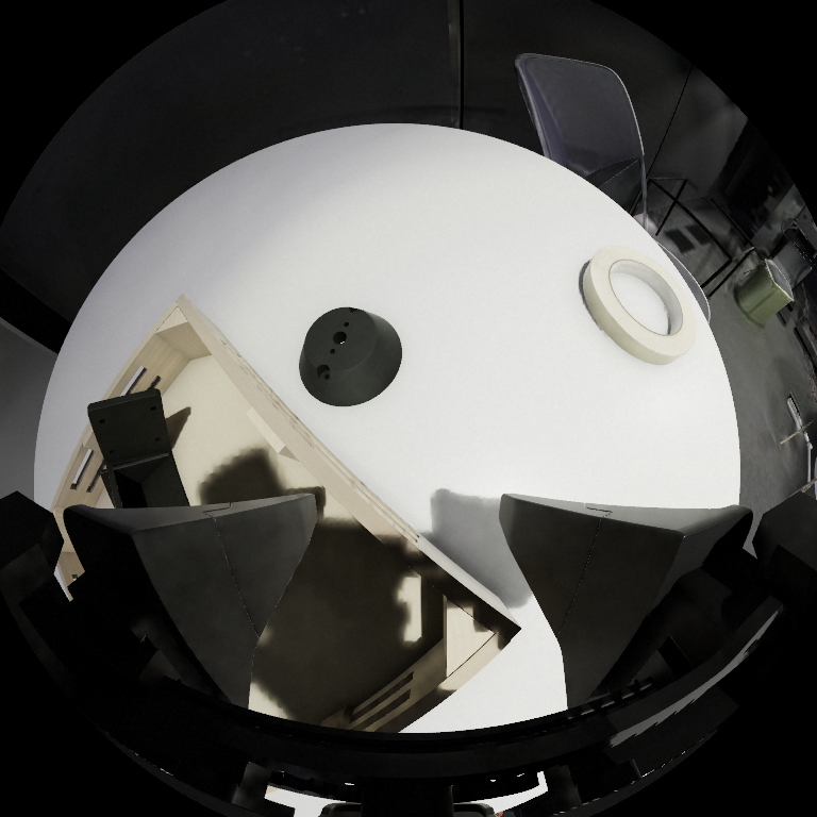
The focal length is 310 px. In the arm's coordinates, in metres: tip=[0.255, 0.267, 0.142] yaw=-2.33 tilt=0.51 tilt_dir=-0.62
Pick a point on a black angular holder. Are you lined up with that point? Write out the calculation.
Black angular holder: at (131, 427)
Going straight down, the gripper lands at: (418, 505)
Gap right in the picture ≈ -0.188 m
Gap up in the picture ≈ 0.034 m
Picture right, in the arm's axes = (cos(yaw), sin(yaw)) = (cos(-2.33), sin(-2.33)) = (-0.688, -0.725)
Picture up, in the arm's axes = (-sin(yaw), cos(yaw)) = (0.725, -0.688)
Move = gap right * picture right + gap up * picture up = -0.188 * (-0.688, -0.725) + 0.034 * (0.725, -0.688) = (0.154, 0.113) m
Target = tip + move = (0.255, 0.267) + (0.154, 0.113) = (0.409, 0.380) m
Length of the move = sqrt(0.154^2 + 0.113^2) = 0.191 m
Lined up (within 0.02 m)? 0.191 >= 0.02, so no
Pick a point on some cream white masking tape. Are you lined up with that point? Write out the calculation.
Cream white masking tape: at (679, 336)
Going straight down, the gripper lands at: (418, 505)
Gap right in the picture ≈ 0.212 m
Gap up in the picture ≈ 0.109 m
Picture right, in the arm's axes = (cos(yaw), sin(yaw)) = (cos(-2.33), sin(-2.33)) = (-0.688, -0.725)
Picture up, in the arm's axes = (-sin(yaw), cos(yaw)) = (0.725, -0.688)
Move = gap right * picture right + gap up * picture up = 0.212 * (-0.688, -0.725) + 0.109 * (0.725, -0.688) = (-0.067, -0.229) m
Target = tip + move = (0.255, 0.267) + (-0.067, -0.229) = (0.188, 0.038) m
Length of the move = sqrt((-0.067)^2 + (-0.229)^2) = 0.239 m
Lined up (within 0.02 m)? 0.239 >= 0.02, so no
